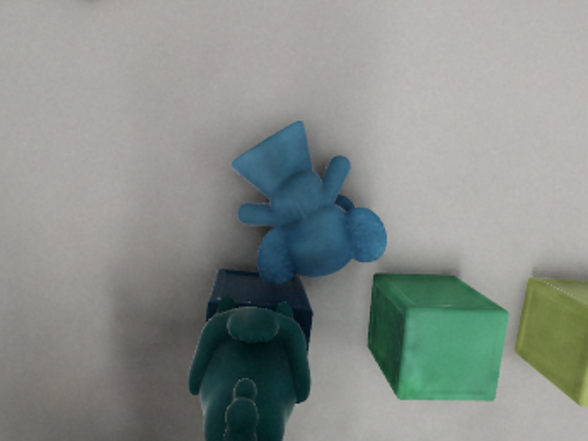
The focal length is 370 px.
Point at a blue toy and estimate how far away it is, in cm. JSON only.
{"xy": [324, 239], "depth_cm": 19.5}
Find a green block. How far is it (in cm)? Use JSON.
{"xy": [466, 331], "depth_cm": 19.2}
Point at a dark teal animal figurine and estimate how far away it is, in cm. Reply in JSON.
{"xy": [241, 382], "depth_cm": 13.3}
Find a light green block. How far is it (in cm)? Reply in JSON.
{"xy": [576, 336], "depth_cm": 20.5}
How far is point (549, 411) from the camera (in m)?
0.263
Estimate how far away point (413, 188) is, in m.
0.232
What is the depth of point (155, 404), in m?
0.255
